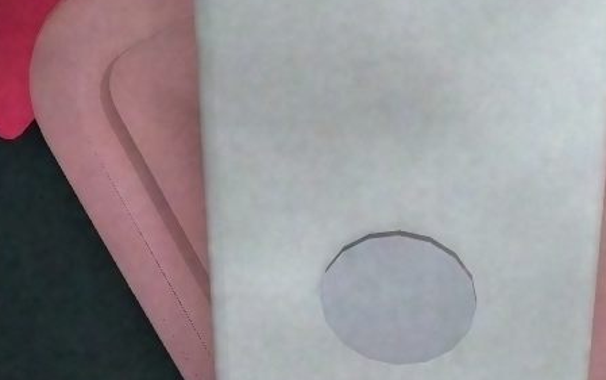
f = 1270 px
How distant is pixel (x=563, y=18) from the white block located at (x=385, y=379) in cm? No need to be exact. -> around 4cm
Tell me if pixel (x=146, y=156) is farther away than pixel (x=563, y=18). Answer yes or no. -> yes
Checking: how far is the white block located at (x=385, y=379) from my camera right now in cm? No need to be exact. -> around 13cm
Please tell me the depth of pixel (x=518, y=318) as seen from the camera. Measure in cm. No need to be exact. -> around 13cm
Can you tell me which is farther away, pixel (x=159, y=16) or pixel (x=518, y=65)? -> pixel (x=159, y=16)
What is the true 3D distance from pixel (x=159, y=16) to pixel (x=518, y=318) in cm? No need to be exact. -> around 5cm
